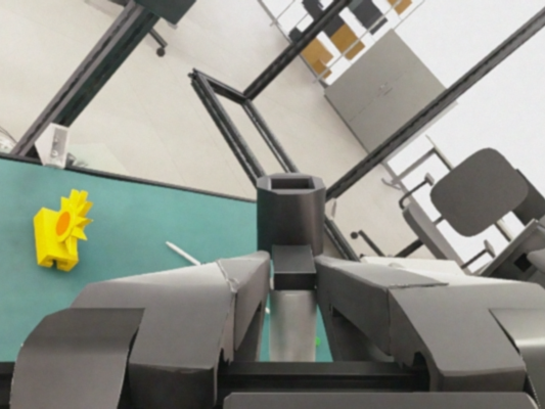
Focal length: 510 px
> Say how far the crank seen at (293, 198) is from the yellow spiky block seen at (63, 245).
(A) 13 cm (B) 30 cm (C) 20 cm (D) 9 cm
B
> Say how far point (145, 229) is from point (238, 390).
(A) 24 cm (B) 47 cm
B
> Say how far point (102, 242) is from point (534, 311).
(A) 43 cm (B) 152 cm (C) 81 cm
A
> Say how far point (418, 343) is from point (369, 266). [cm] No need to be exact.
5 cm
